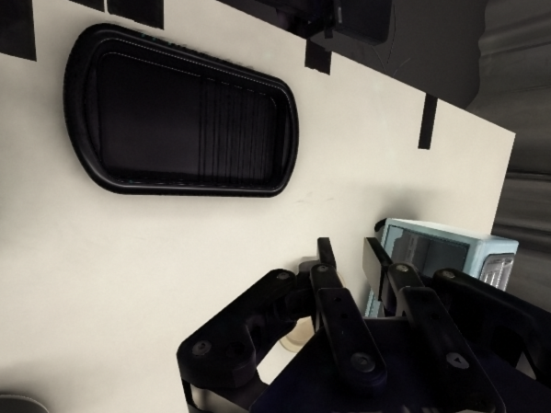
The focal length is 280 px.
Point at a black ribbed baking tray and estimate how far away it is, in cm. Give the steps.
Location: (177, 132)
Opposite edges: (154, 194), (200, 52)
Size in pixels = √((200 − 154)² + (194 − 52)²) = 149 px
Physical size ≈ 15.9 cm
Depth = focal length × physical size / size in pixels = 280 × 15.9 / 149 = 29.9 cm
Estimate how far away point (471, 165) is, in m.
0.78
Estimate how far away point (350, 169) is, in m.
0.50
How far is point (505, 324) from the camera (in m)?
0.10
